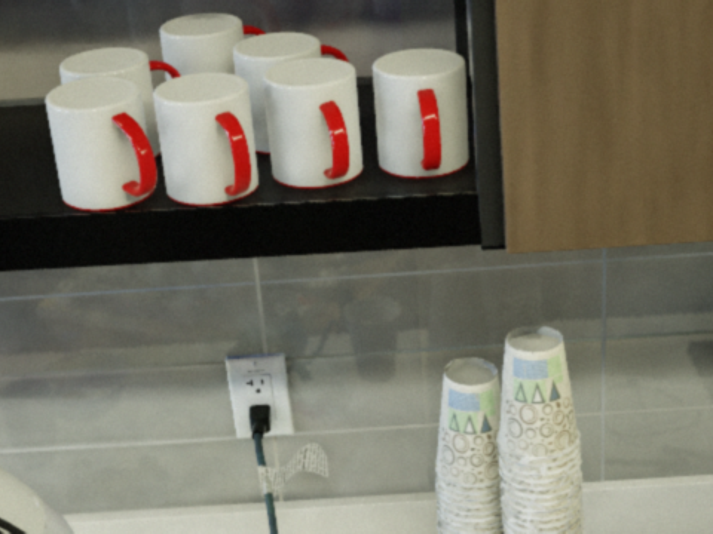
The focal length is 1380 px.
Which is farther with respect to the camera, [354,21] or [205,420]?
[205,420]

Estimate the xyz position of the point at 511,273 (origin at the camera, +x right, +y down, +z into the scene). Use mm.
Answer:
(178, 8, 1586)

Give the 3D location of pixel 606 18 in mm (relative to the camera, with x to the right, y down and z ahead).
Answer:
(199, -197, 1095)

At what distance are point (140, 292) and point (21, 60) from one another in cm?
29.9

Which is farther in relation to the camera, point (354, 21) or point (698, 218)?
point (354, 21)

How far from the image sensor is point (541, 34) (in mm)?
1101

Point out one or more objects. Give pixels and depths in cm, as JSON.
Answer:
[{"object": "mug", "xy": [422, 113], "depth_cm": 116.8}]

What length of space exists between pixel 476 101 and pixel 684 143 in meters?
0.176

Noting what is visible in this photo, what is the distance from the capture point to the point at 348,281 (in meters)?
1.591

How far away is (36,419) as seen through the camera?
167.7cm

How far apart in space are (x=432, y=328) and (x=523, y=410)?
225mm

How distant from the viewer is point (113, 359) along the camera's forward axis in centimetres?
163.9

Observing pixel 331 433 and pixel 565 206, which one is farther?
pixel 331 433

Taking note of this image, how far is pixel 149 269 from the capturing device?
1585mm

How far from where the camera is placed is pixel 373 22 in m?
1.455

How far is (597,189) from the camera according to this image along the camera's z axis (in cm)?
116.1

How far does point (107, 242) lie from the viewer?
1203 mm

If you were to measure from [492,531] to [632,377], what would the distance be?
0.264 meters
